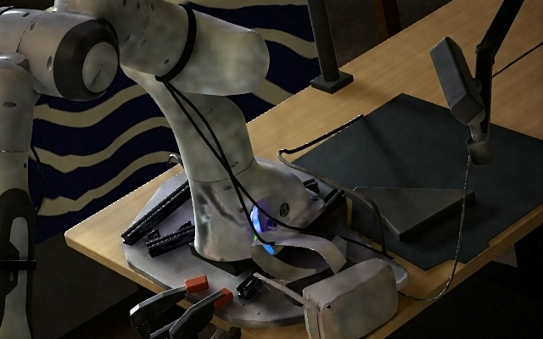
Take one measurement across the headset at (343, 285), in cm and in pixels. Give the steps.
Physical size ≈ 20.2 cm
Opposite edges: (264, 285), (396, 285)
Size in pixels = 396 - 264 = 132 px
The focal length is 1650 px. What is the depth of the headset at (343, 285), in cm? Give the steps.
Depth = focal length * physical size / size in pixels = 1650 * 20.2 / 132 = 252.5 cm
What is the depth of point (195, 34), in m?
2.404
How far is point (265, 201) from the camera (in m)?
2.611
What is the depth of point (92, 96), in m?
2.200
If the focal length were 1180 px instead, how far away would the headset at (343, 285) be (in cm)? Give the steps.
Depth = focal length * physical size / size in pixels = 1180 * 20.2 / 132 = 180.6 cm
